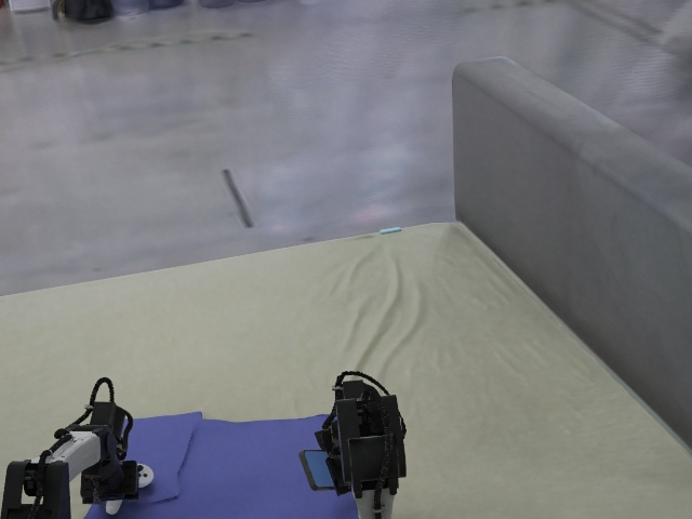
Can you tell me whether the spot at (384, 451) or the spot at (94, 389) is closer to the camera?
a: the spot at (94, 389) b: the spot at (384, 451)
Answer: b
In terms of distance from the camera, does the spot at (367, 437) exceed the spot at (114, 427)?
a: No b: Yes
Answer: a
Tell me the distance from the viewpoint to the spot at (37, 474).
a: 6 ft b: 11 ft
Answer: a
Along the viewing direction, how far away is the spot at (118, 429)?
a: 1 ft b: 3 ft c: 7 ft d: 2 ft
Answer: c
Range to the spot at (333, 484)?
a: 24 ft b: 13 ft c: 4 ft d: 7 ft
Answer: d
